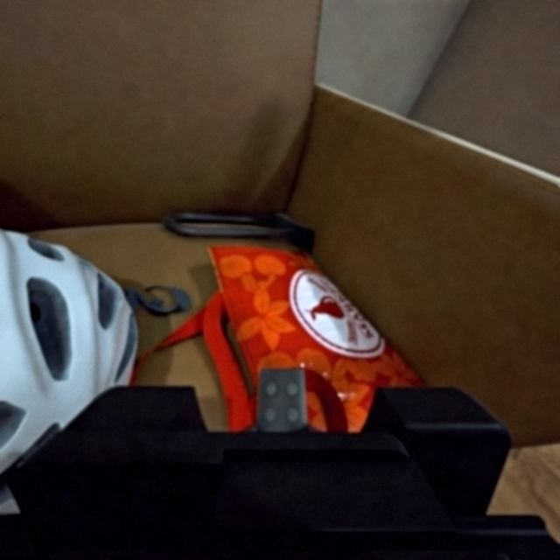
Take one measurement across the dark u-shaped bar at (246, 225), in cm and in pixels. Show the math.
Physical size ≈ 28.1 cm
Opposite edges: (164, 218), (314, 232)
Size in pixels = √((314 − 164)² + (232 − 218)²) = 151 px
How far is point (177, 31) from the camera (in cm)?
29.1
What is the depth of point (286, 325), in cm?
25.9
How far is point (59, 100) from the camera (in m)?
0.28
